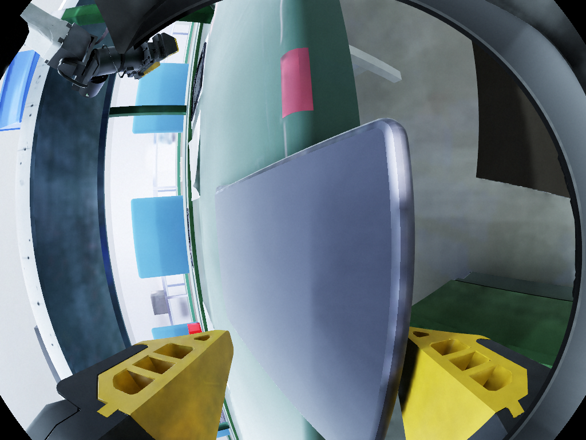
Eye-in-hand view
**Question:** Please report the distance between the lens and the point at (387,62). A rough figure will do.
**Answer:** 0.78 metres

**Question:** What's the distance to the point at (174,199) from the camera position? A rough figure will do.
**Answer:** 1.48 metres

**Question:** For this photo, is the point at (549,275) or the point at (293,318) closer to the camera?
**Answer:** The point at (293,318)

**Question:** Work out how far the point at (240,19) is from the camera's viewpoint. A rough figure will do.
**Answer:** 0.20 metres

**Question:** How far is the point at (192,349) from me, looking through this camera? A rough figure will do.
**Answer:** 0.07 metres

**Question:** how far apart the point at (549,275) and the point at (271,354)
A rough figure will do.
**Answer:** 0.76 metres

